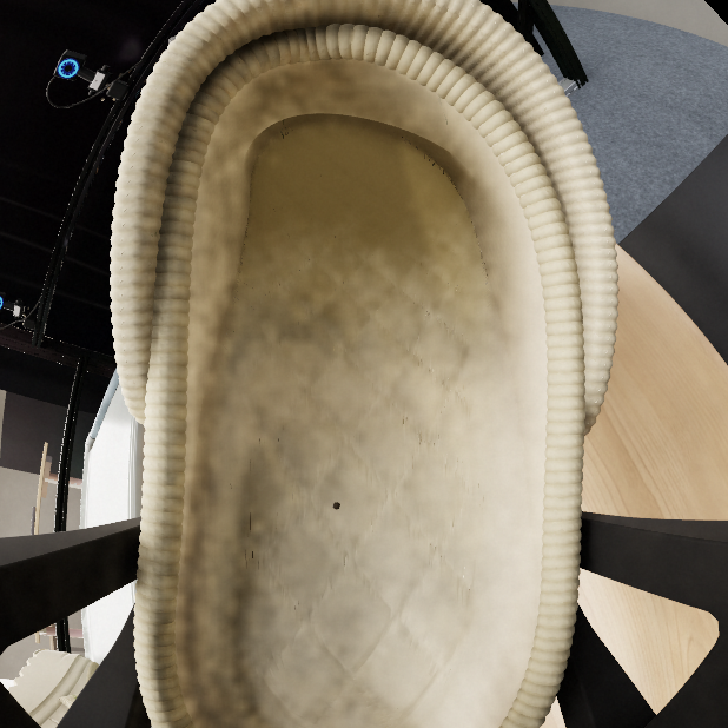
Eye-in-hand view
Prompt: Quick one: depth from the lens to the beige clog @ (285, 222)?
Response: 131 mm.

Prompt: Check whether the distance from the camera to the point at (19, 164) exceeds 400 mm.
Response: Yes.

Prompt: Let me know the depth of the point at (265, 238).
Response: 124 mm.

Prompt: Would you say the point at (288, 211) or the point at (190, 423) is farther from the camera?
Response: The point at (288, 211).

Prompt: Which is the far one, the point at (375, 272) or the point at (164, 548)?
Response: The point at (375, 272).

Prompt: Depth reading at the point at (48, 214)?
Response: 905 mm.

